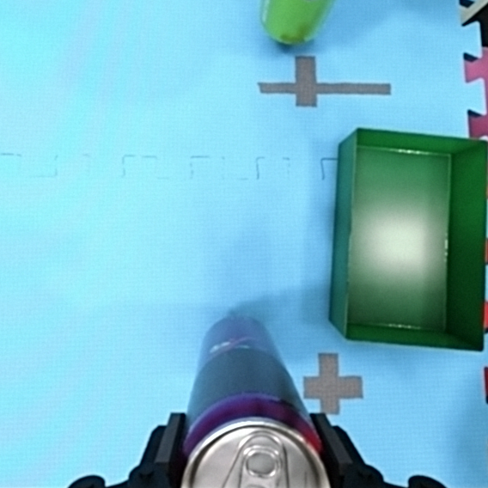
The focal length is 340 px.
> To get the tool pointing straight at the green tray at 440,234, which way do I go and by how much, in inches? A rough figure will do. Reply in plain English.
Just 7 inches to the right and 4 inches up.
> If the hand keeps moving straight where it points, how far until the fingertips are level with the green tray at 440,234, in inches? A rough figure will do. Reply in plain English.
Still 5 inches.
